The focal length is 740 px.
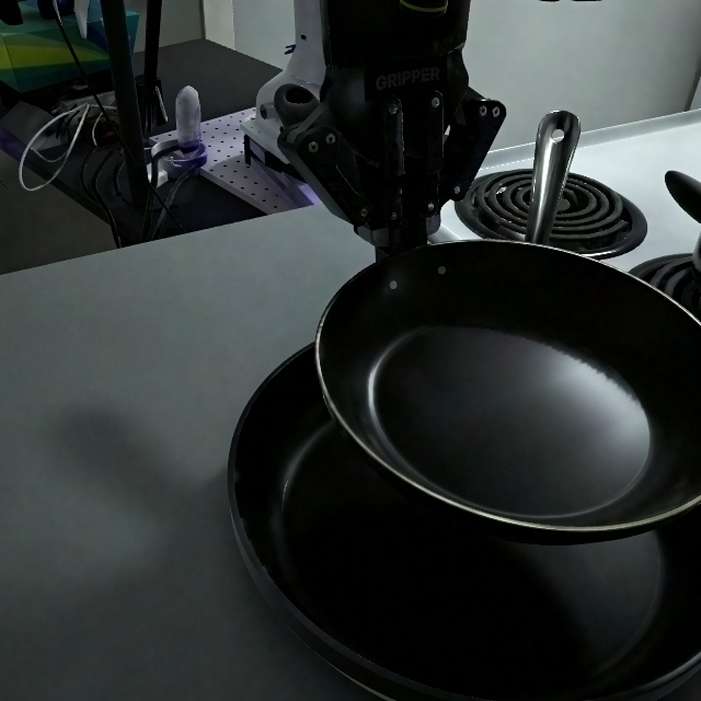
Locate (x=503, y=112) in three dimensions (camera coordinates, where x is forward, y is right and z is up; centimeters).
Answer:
(41.0, 8.5, 13.2)

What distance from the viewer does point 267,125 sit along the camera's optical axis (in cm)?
108.2

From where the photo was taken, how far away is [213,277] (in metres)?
0.612

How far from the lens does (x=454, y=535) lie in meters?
0.407

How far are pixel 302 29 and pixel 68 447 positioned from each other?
691 mm

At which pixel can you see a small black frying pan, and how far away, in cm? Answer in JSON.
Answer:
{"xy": [510, 388], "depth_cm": 38.4}

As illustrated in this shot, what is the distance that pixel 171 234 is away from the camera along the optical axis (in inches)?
39.45

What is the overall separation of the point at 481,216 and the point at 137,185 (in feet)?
1.681

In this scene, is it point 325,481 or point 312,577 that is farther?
point 325,481

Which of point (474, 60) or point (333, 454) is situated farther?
point (474, 60)

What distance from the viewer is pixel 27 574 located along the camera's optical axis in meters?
0.382

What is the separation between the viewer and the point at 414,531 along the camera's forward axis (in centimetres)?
40.8

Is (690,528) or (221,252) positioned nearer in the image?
(690,528)

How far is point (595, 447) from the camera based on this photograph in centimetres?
35.6

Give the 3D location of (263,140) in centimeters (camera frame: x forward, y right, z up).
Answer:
(106.0, -12.5, 30.1)

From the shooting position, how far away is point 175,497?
1.398 feet

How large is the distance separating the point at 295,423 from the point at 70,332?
20.2cm

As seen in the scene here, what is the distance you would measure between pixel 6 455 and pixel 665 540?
38.7 centimetres
